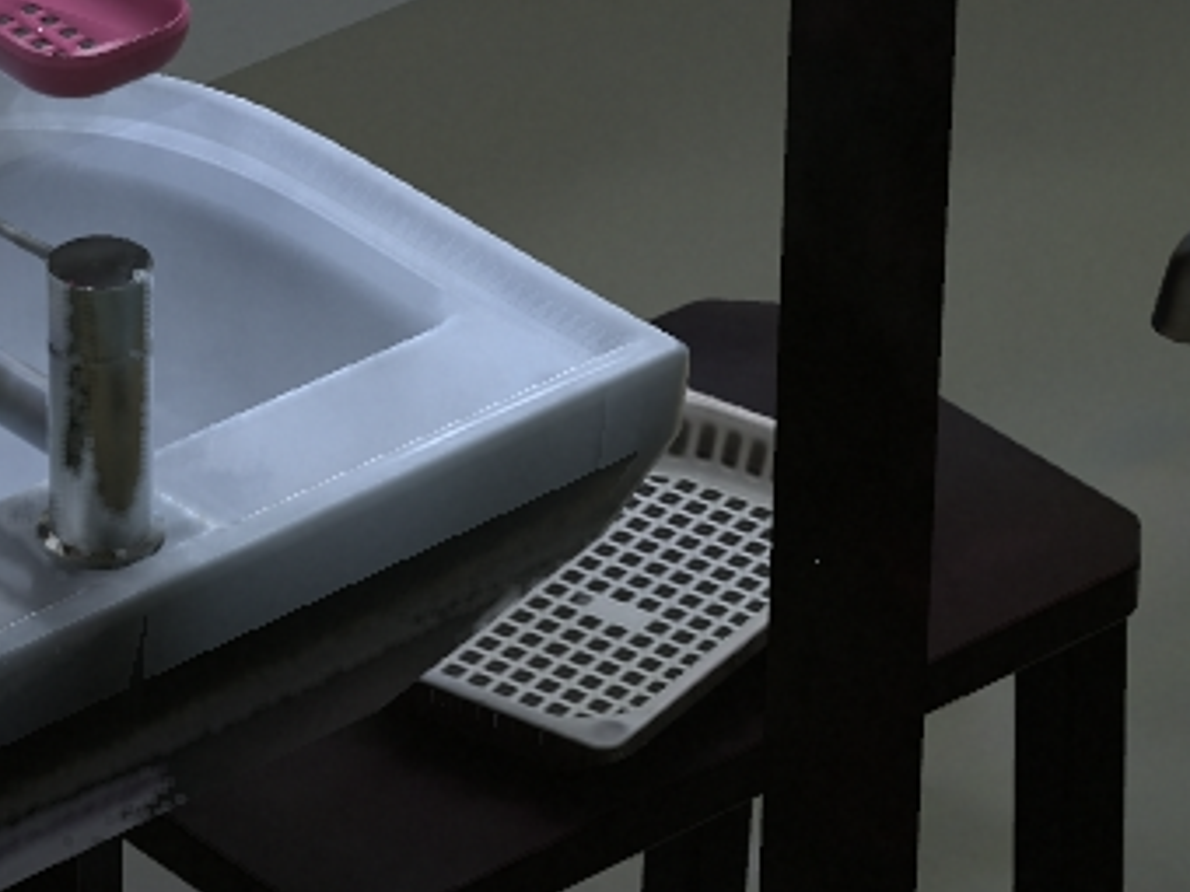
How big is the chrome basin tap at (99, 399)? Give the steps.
True size ≈ 14.0 cm
Edges: (99, 234), (99, 569)
Size in the image = 569 - 234 = 335 px
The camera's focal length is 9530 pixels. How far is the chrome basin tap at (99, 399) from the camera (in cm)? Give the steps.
Distance from the camera = focal length * true size / size in the image = 9530 * 14.0 / 335 = 398.3 cm
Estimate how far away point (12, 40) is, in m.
3.718
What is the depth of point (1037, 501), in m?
4.496
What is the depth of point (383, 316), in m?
4.112
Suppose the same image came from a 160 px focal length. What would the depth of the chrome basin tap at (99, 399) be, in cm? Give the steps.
Distance from the camera = focal length * true size / size in the image = 160 * 14.0 / 335 = 6.7 cm
